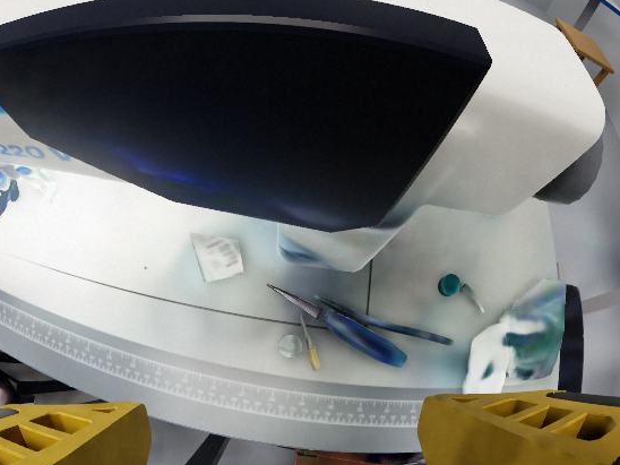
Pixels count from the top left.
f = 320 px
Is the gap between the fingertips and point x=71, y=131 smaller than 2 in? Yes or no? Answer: no
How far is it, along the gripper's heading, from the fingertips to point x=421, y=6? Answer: about 0.9 in
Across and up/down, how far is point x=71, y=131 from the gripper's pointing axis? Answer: left: 3.1 in, up: 3.3 in
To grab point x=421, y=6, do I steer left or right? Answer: right
